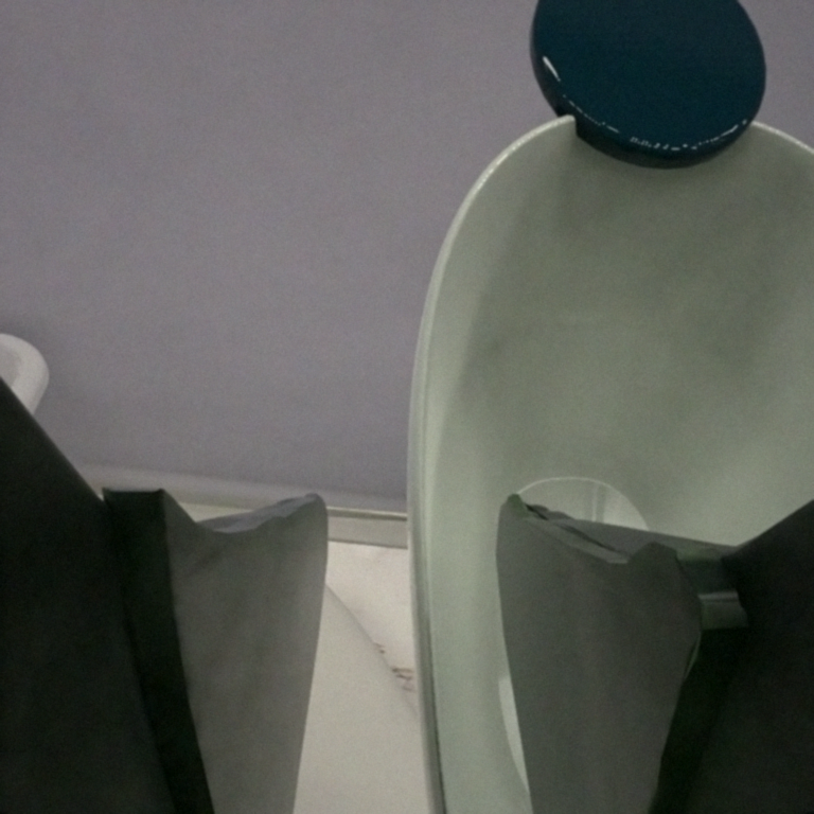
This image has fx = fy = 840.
What left-right shift would put the TCP in line with point 69,233? Roughly is fine.
left 17 cm

what's the side-to-side gap from the fingers to point 363,99
Roughly is fine.
left 2 cm

How much reach is still needed along the approach axis to get level with point 363,99? Roughly is fine.
30 cm

Is point 289,128 inside 74 cm of the manipulator's finger tips? Answer yes or no.
yes

